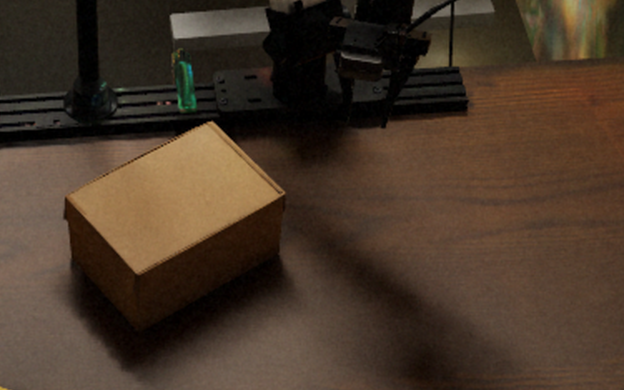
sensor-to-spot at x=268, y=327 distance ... 1.9 meters
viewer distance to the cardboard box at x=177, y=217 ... 1.8 meters
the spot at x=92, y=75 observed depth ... 2.0 meters
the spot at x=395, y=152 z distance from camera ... 2.0 meters
